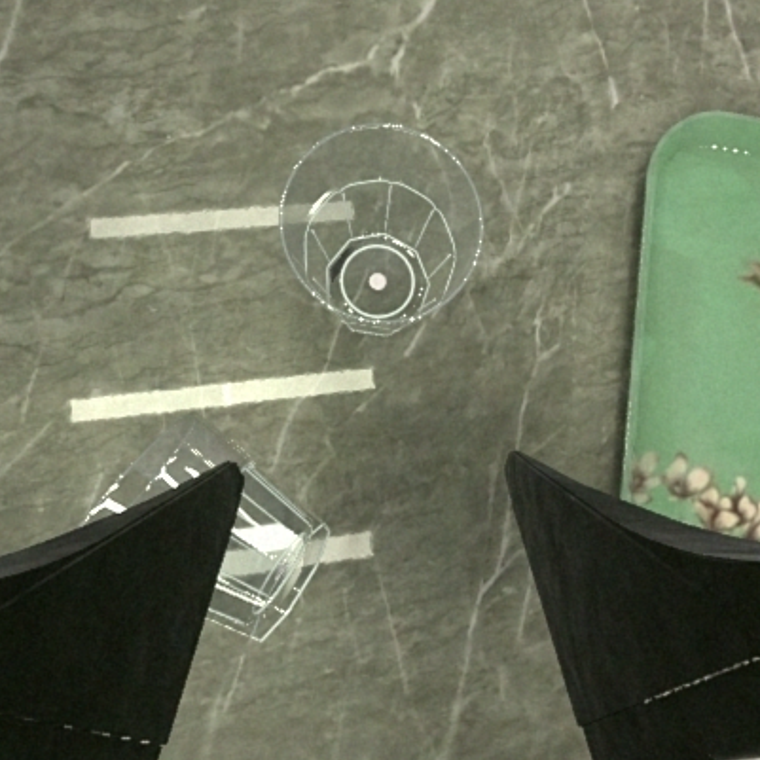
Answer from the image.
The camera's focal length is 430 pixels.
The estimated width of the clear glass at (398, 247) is 0.083 m.
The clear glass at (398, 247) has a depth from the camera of 0.259 m.
